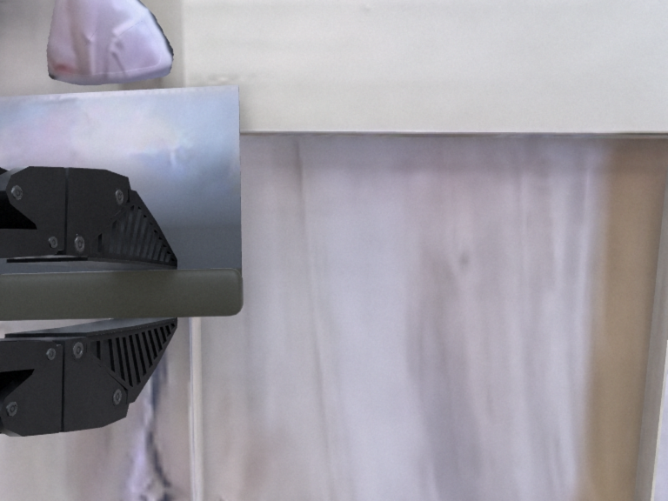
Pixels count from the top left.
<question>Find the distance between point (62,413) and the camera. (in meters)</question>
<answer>About 0.127 metres</answer>
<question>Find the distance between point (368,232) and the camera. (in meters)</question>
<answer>About 0.228 metres</answer>
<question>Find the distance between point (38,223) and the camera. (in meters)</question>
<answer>About 0.119 metres</answer>
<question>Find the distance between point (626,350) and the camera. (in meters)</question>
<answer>About 0.228 metres</answer>
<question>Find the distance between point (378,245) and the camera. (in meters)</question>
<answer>About 0.229 metres</answer>
